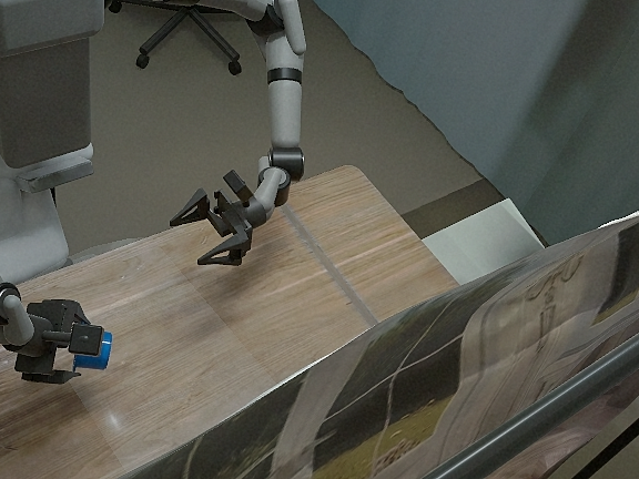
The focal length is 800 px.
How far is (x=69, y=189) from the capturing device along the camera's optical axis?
8.763 feet

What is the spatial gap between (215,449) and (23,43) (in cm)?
97.4

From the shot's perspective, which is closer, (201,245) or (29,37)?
(29,37)

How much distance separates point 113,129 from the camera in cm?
289.1

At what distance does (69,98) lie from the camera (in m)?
1.410

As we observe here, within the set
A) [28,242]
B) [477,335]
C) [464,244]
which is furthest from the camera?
[464,244]

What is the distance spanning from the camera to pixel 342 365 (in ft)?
1.586

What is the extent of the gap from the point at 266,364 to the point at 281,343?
52 mm

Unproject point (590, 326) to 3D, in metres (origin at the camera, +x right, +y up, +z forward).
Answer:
(0.267, -0.086, 0.787)

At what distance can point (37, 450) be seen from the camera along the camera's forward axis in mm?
1210

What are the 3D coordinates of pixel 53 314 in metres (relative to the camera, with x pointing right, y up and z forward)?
(-0.385, -0.108, 1.147)

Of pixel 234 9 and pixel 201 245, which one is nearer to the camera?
pixel 234 9

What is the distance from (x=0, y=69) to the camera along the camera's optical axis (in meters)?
1.284

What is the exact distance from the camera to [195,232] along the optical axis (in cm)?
154.5

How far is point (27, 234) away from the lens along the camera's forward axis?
1.646 metres

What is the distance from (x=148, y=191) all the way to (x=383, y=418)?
2.236m

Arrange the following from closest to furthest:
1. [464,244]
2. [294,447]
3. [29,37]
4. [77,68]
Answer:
[294,447]
[29,37]
[77,68]
[464,244]

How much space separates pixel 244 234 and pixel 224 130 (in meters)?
1.762

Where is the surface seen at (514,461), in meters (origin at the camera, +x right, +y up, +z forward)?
(0.305, -0.348, 1.252)

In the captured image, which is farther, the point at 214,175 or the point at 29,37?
the point at 214,175

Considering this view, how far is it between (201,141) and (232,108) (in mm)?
233

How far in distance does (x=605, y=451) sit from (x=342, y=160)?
1724 mm

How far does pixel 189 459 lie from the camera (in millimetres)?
436
